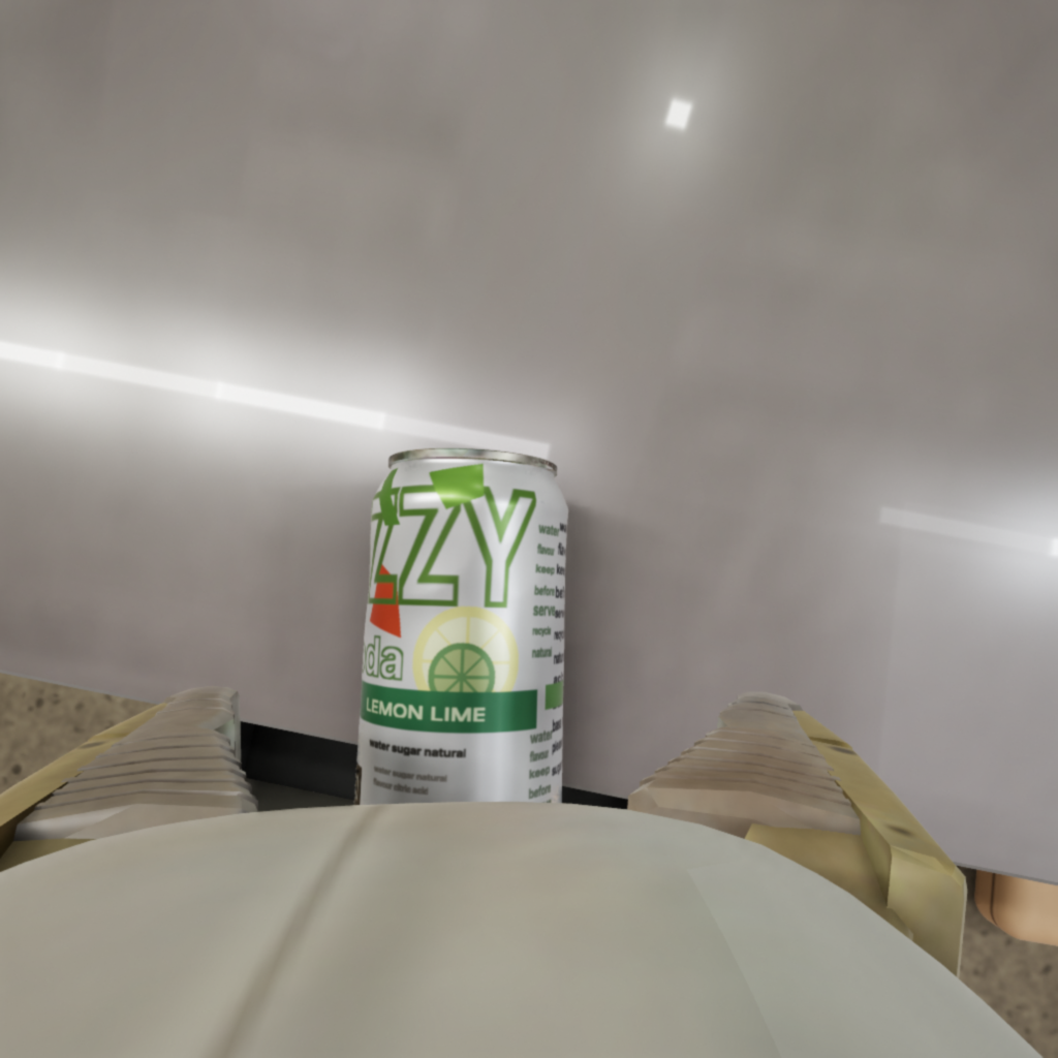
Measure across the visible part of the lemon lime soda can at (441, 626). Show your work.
Real size ≈ 6.0 cm
Endpoints: (364, 625), (564, 629)
Size in the image = √((564 - 364)² + (629 - 625)²) = 200 px
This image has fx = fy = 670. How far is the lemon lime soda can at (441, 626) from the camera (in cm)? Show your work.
Depth = focal length × real size / size in the image = 670 × 6.0 / 200 = 20.1 cm
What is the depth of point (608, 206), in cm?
26.5
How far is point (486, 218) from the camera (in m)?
0.265
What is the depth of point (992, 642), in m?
0.245
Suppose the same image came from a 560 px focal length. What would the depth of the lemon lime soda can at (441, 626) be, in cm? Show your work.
Depth = focal length × real size / size in the image = 560 × 6.0 / 200 = 16.8 cm
